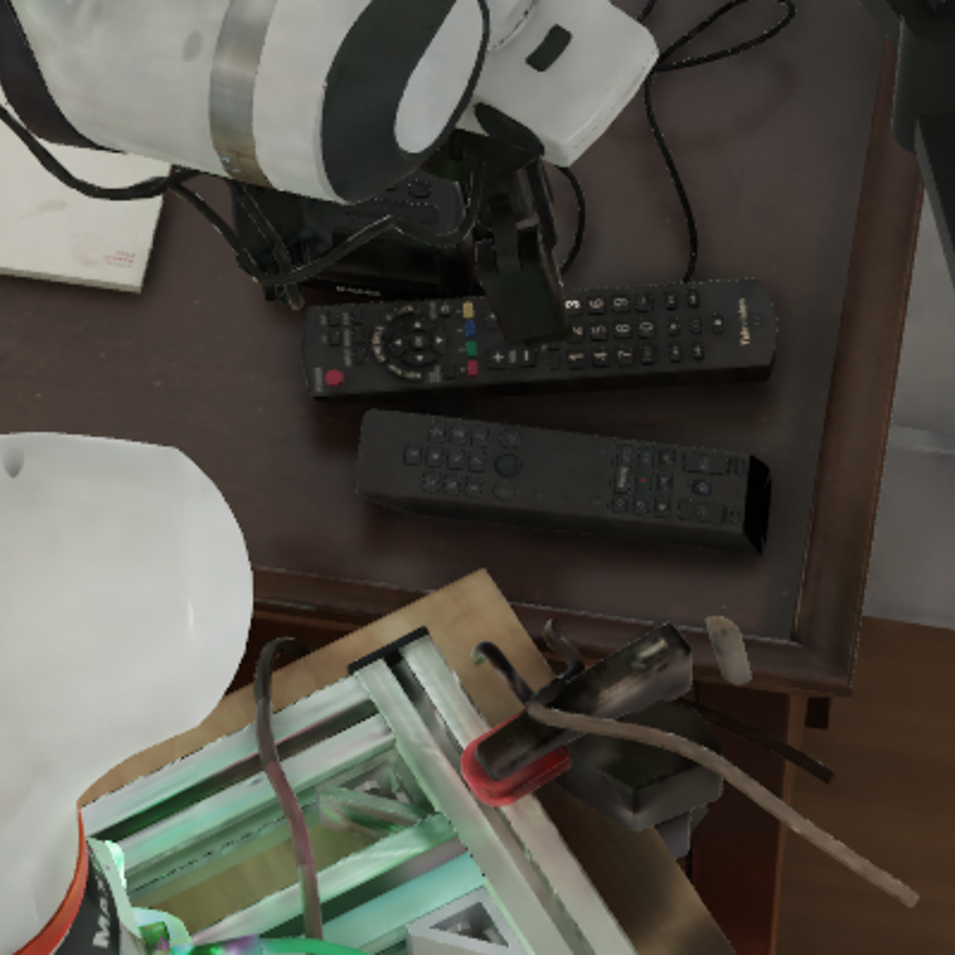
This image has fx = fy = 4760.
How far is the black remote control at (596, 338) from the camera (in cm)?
213.3
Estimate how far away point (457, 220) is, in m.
2.146
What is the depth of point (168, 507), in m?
1.541
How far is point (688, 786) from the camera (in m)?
1.939
